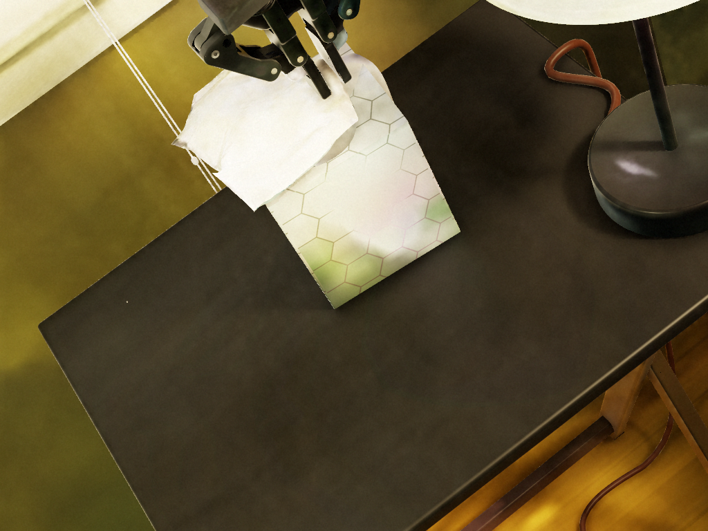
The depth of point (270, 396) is 1.0 metres.
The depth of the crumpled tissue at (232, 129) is 0.9 metres.
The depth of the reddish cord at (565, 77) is 1.0 metres.
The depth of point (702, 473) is 1.5 metres.
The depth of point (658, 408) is 1.6 metres.
